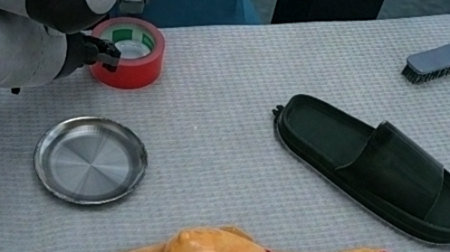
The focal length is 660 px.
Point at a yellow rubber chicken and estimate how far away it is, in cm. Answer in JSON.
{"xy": [203, 248], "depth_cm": 66.0}
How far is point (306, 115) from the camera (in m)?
0.877
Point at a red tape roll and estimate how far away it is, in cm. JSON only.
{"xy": [123, 30], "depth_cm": 93.5}
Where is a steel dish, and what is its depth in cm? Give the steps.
Location: (110, 166)
Edge pixels: (33, 160), (148, 160)
Size in the image = 148 - 33 = 115 px
Physical size: about 13.7 cm
Distance from the camera = focal length * physical size / size in the image = 660 * 13.7 / 115 = 78.6 cm
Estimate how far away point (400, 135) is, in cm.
79.0
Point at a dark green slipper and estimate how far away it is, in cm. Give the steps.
Location: (355, 163)
Edge pixels: (351, 198), (402, 132)
Size in the image = sqrt((402 - 351)^2 + (198 - 132)^2) = 83 px
Physical size: about 10.2 cm
Distance from the camera = focal length * physical size / size in the image = 660 * 10.2 / 83 = 81.1 cm
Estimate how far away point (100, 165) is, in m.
0.802
